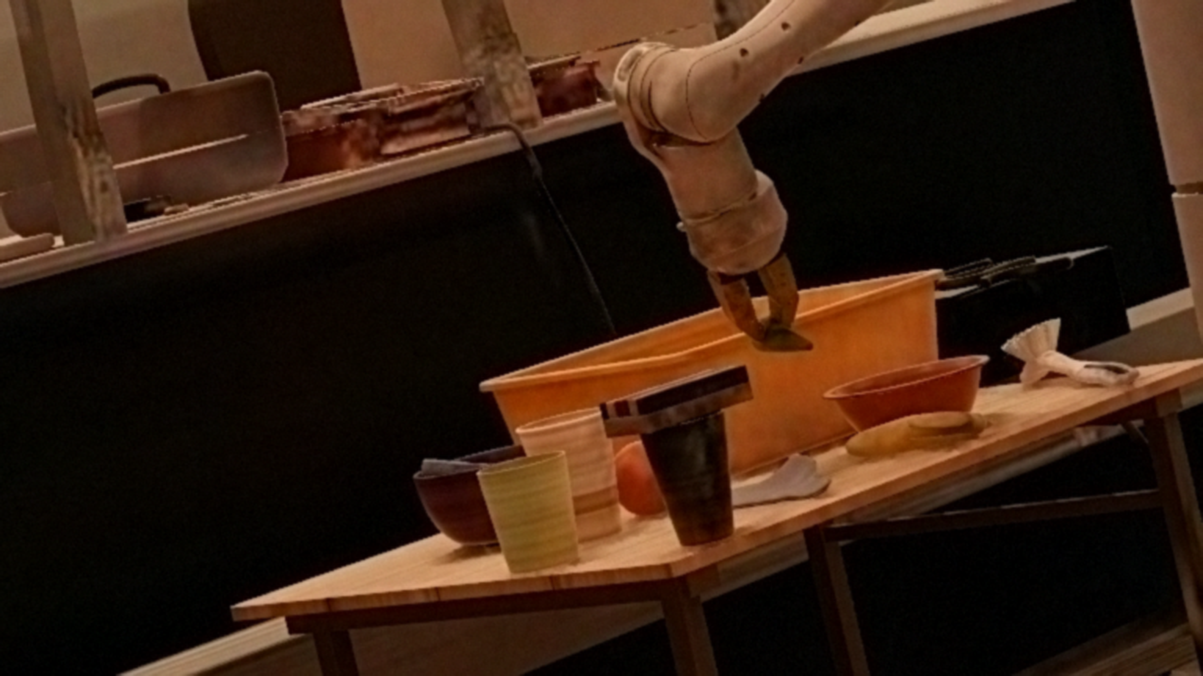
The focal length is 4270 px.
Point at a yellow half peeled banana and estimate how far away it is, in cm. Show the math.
Location: (931, 435)
Opposite edges: (846, 445), (988, 419)
Size in pixels = sqrt((988 - 846)^2 + (445 - 419)^2) = 144 px
Physical size ≈ 13.6 cm
Depth = focal length * physical size / size in pixels = 4270 * 13.6 / 144 = 403.3 cm
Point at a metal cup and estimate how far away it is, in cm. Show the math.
Location: (699, 463)
Opposite edges: (661, 492), (729, 472)
Size in pixels = sqrt((729 - 661)^2 + (492 - 472)^2) = 71 px
Physical size ≈ 6.1 cm
Depth = focal length * physical size / size in pixels = 4270 * 6.1 / 71 = 366.9 cm
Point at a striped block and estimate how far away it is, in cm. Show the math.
Location: (688, 404)
Opposite edges: (603, 425), (748, 378)
Size in pixels = sqrt((748 - 603)^2 + (425 - 378)^2) = 152 px
Physical size ≈ 13.8 cm
Depth = focal length * physical size / size in pixels = 4270 * 13.8 / 152 = 387.7 cm
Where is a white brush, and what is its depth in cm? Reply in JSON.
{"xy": [1025, 349], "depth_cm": 424.1}
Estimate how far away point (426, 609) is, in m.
3.877
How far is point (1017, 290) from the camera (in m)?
4.837
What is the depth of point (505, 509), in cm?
372.8
